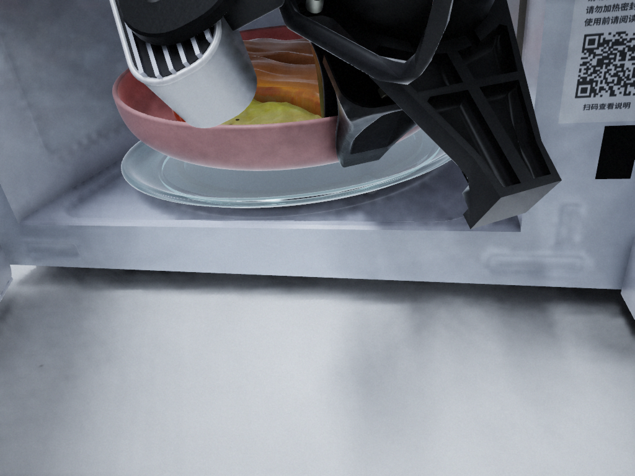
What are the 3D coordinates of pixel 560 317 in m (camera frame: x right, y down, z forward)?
(0.117, 0.038, 0.230)

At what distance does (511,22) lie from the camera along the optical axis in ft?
0.494

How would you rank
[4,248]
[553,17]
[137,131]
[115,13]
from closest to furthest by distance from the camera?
[115,13]
[553,17]
[137,131]
[4,248]

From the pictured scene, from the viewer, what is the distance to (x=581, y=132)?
0.188 m

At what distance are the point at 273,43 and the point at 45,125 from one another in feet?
0.520

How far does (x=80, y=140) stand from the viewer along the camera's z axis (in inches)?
13.13

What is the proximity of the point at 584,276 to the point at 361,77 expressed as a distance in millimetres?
140

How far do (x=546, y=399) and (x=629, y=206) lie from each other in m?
0.087

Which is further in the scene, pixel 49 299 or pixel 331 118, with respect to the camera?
pixel 49 299

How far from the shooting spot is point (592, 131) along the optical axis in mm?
187

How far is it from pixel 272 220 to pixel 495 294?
4.85 inches

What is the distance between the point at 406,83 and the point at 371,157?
129mm

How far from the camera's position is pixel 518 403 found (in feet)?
0.619

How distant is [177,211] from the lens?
27.8 centimetres

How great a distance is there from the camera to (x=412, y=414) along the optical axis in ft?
0.621

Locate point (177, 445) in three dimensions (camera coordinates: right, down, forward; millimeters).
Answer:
(-55, 82, 188)

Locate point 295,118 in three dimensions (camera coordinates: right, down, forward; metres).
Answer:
(-0.012, -0.063, 0.249)

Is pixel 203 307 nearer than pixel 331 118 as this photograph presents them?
No

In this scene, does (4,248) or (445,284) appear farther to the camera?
(4,248)

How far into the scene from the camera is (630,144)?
18.6cm

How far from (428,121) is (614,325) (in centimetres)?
15.6

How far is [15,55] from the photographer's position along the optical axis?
0.926ft

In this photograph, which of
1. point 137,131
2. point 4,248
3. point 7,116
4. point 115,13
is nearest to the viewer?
point 115,13
